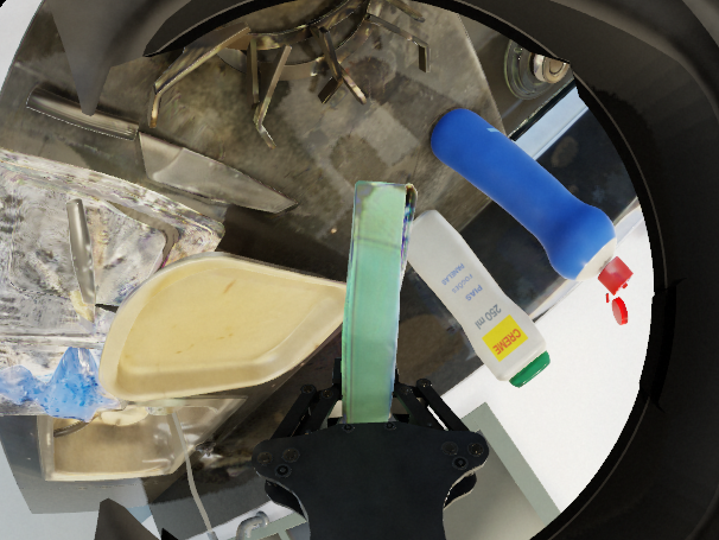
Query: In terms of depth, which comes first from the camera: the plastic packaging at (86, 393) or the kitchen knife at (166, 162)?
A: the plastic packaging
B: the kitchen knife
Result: B
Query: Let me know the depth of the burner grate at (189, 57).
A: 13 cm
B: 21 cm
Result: A
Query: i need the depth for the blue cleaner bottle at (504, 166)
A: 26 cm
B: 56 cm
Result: A
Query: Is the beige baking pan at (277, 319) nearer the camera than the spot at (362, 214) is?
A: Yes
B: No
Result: B
